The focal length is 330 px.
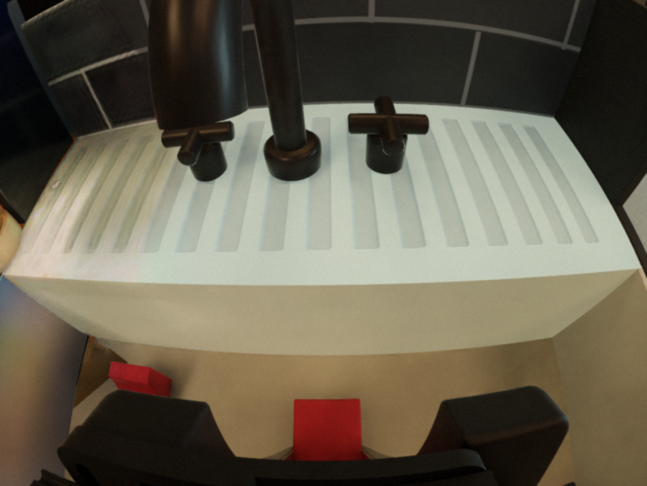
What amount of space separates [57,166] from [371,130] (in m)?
0.208

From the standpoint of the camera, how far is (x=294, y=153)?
0.443 feet

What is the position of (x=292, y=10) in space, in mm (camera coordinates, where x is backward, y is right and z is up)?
(-91, -10, 77)

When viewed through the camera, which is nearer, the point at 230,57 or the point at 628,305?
the point at 230,57

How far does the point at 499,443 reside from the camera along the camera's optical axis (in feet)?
0.118

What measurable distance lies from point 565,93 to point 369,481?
0.233m

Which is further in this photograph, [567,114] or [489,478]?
[567,114]

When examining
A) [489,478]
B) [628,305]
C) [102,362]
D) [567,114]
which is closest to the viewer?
[489,478]

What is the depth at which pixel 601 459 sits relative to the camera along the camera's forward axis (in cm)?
10.9

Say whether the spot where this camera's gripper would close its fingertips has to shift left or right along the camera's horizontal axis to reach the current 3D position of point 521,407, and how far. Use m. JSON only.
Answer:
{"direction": "right", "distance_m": 0.030}

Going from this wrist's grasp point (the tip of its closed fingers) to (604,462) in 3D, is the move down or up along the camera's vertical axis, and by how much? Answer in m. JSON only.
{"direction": "down", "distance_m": 0.021}

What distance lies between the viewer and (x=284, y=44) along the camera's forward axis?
0.098 meters

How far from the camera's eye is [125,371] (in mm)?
157

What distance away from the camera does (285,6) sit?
3.41 inches

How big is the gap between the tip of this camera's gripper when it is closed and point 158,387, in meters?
0.102

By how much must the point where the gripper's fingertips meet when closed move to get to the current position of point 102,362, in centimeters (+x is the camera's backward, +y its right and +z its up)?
(-5.3, -15.7, 1.4)

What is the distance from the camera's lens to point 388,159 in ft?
0.450

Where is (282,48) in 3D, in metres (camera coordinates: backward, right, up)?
(-0.099, -0.014, 0.066)

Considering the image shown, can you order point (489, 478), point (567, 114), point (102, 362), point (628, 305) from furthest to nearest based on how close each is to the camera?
point (102, 362), point (567, 114), point (628, 305), point (489, 478)

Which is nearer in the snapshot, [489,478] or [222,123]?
[489,478]

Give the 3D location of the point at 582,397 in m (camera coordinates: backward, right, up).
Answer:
(-0.140, 0.155, -0.092)

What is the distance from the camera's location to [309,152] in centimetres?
13.6

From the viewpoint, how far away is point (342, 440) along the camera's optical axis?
12.1cm

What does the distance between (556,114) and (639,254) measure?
11.1cm

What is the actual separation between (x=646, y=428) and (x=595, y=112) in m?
0.170

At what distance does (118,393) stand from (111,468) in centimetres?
1.7

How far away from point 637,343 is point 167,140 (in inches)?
9.59
